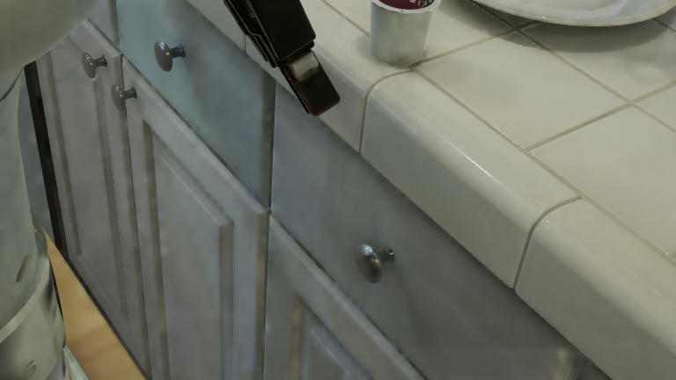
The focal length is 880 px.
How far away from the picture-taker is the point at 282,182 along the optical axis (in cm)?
77.1

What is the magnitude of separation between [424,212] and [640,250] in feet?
0.54

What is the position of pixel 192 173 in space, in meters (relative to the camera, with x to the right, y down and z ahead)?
(-0.156, -0.017, 0.939)

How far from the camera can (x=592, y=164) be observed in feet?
1.78

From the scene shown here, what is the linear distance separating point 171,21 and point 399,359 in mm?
393

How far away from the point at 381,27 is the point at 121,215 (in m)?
0.71

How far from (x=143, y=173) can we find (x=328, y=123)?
486mm

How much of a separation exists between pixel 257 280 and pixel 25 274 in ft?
1.84

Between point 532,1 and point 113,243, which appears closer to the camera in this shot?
point 532,1

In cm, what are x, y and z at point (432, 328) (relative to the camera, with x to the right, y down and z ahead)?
(7.0, 10.2, 64.7)

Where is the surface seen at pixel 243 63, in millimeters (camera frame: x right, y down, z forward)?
(-82, -109, 756)

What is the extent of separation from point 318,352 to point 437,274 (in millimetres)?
247

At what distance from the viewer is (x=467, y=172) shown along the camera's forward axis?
0.54 metres

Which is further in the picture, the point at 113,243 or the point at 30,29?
the point at 113,243

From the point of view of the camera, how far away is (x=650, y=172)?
540mm

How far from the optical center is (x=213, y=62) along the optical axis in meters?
0.80

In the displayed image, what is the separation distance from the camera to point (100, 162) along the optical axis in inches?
47.48

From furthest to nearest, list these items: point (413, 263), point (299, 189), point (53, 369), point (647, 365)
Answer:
point (299, 189)
point (413, 263)
point (647, 365)
point (53, 369)

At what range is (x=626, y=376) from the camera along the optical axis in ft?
1.57

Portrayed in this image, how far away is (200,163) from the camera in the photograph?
911 mm

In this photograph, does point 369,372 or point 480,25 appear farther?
point 369,372

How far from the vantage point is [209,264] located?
0.99m

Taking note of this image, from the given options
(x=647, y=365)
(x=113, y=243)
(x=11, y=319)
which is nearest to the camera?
(x=11, y=319)
